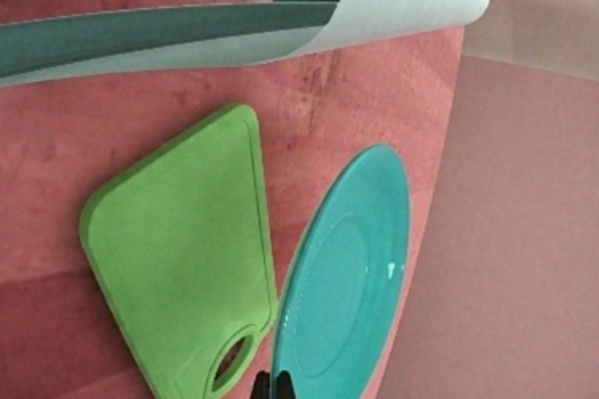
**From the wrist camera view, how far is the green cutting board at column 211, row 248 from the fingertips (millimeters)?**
The fingertips are 88 mm from the green cutting board at column 211, row 248.

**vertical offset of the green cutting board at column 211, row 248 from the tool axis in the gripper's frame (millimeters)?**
The up/down offset of the green cutting board at column 211, row 248 from the tool axis, in the gripper's frame, is 23 mm down.

